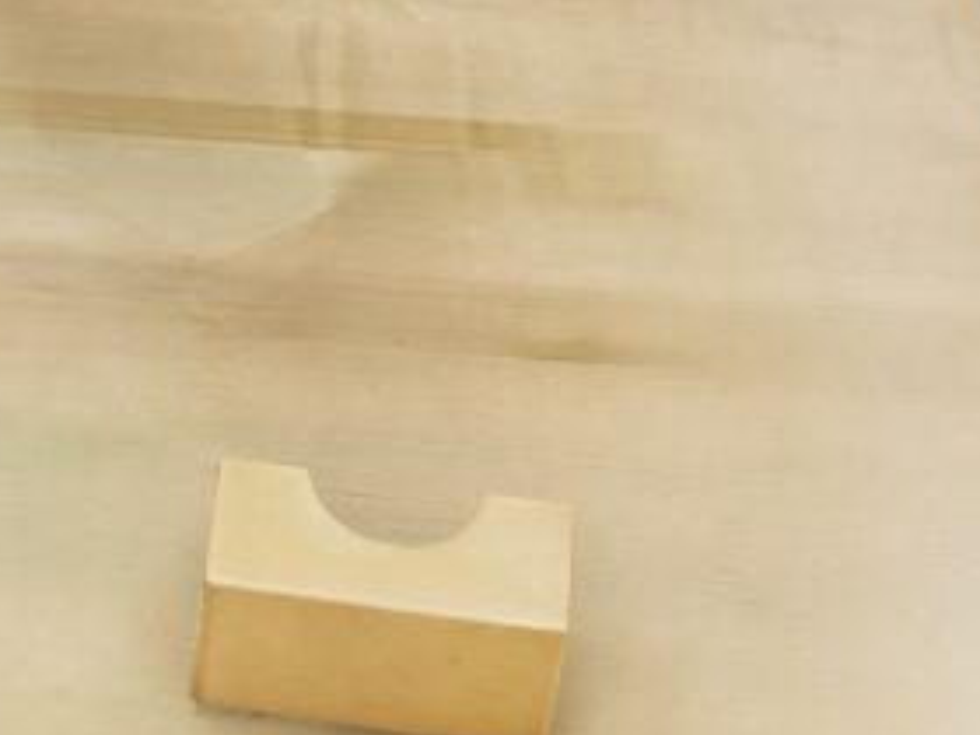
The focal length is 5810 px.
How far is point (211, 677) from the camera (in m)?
1.220
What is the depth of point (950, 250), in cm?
134.3
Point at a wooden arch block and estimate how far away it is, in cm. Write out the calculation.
Location: (467, 603)
Edges: (203, 580), (566, 629)
Size in the image = sqrt((566 - 203)^2 + (629 - 580)^2) = 366 px
Actual size: about 7.6 cm
Distance from the camera = focal length * actual size / size in the image = 5810 * 7.6 / 366 = 120.6 cm
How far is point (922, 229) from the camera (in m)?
1.347
